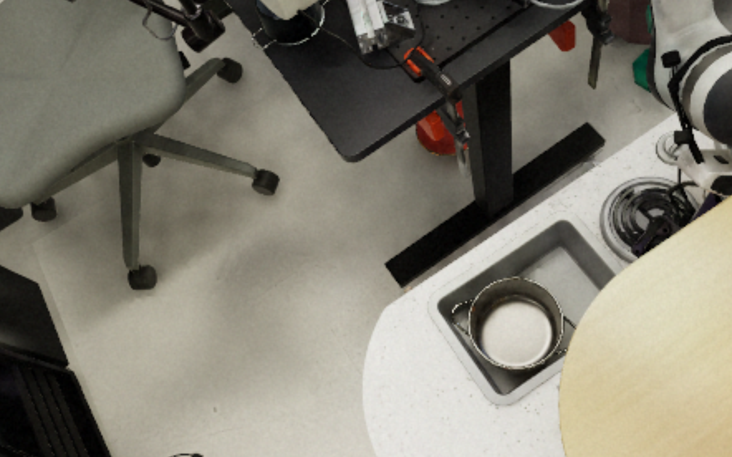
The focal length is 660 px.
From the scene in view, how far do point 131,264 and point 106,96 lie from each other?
1.524 ft

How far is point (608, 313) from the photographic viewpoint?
1.504 ft

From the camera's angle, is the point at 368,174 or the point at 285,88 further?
the point at 285,88

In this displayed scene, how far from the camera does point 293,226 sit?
167.2 cm

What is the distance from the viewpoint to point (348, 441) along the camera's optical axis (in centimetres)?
143.4

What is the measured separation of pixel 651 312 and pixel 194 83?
1523 mm

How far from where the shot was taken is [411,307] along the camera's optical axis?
0.931 metres

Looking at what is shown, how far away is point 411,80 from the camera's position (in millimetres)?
914

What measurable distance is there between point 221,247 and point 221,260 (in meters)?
0.036

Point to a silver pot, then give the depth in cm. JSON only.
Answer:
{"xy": [507, 313], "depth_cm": 96.4}

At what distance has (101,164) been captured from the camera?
171.0cm

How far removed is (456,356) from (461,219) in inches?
27.18

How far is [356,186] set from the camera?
1.679 m

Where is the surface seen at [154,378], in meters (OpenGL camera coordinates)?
(-0.502, -0.358, -1.589)

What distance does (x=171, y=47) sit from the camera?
1.309 meters

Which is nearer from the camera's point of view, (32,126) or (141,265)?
(32,126)

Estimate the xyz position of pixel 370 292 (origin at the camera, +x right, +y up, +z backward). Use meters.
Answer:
(0.010, -0.151, -1.559)

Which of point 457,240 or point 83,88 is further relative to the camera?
point 457,240
